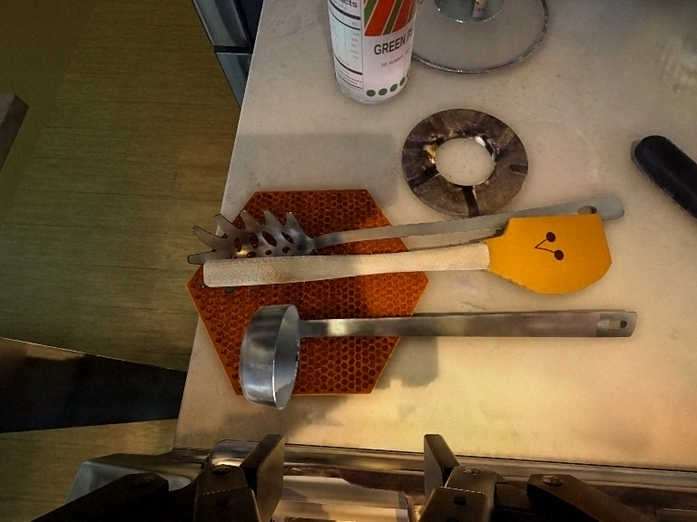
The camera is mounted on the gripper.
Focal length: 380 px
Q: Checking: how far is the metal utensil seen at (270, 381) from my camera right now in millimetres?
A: 224
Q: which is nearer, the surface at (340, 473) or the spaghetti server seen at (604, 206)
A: surface at (340, 473)
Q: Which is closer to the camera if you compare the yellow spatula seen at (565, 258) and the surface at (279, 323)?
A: surface at (279, 323)
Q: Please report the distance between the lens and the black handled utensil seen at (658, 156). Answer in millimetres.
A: 316
